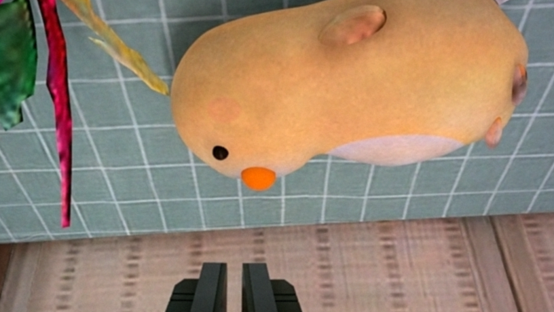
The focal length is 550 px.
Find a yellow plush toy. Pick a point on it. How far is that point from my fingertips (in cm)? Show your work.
Where the fingertips would meet: at (234, 304), depth ≈ 15.4 cm
Yellow plush toy: at (428, 86), depth ≈ 28.5 cm
Forward = object depth - fingertip depth = 28.5 - 15.4 = 13.1 cm
Right of the fingertips ≈ 9.5 cm
Down from the fingertips ≈ -8.9 cm
Straight-line distance = √(forward² + right² + down²) = √(13.1² + 9.5² + (-8.9)²) = 18.5 cm
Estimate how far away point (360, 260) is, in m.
0.538
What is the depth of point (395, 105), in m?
0.292
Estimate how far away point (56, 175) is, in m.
0.474
